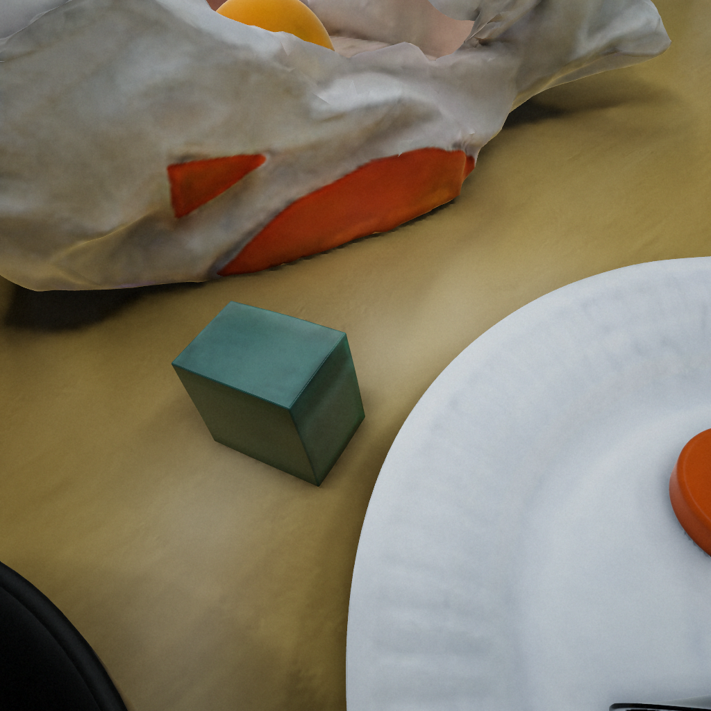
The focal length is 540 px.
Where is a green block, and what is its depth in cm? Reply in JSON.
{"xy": [271, 380], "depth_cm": 13.4}
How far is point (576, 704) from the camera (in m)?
0.109
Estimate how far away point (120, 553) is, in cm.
14.9
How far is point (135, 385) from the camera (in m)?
0.193
